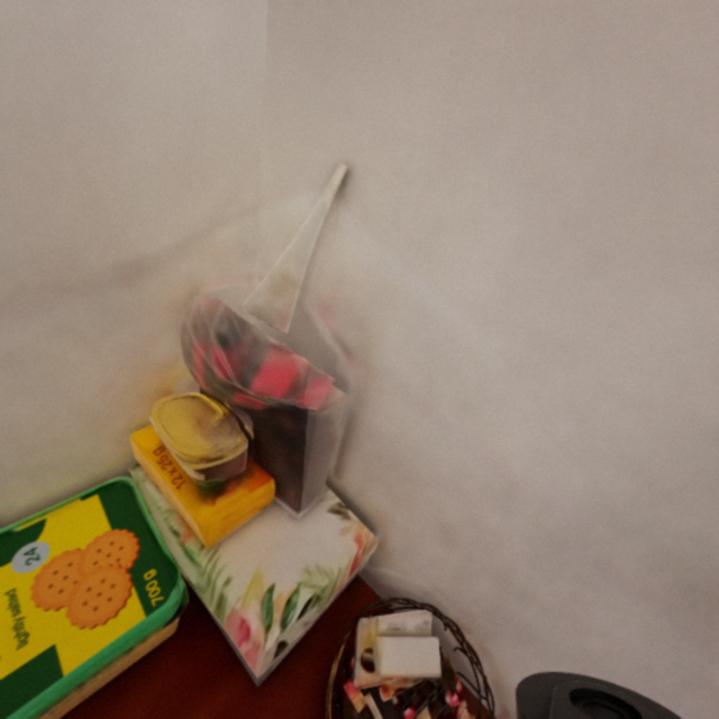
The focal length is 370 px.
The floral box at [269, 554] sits 0.461 m from the camera.
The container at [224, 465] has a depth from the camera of 0.436 m.
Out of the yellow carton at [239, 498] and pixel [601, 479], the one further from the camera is the yellow carton at [239, 498].
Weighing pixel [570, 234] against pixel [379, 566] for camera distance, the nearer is pixel [570, 234].
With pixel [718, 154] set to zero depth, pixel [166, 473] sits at 0.253 m.
